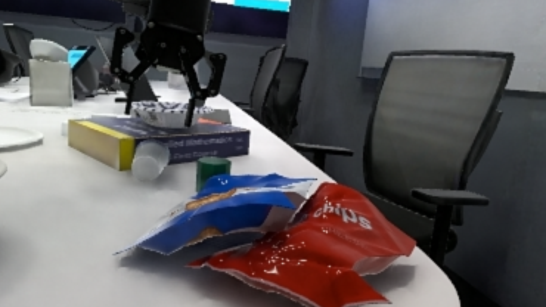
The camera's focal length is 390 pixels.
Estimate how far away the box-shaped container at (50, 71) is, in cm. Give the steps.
True size ≈ 18.3 cm
Opposite edges: (51, 41), (51, 105)
Apparent size = 105 - 41 = 64 px
Depth = focal length × true size / apparent size = 390 × 18.3 / 64 = 111.5 cm
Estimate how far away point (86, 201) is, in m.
0.408
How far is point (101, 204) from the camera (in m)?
0.403
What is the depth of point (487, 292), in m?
1.603
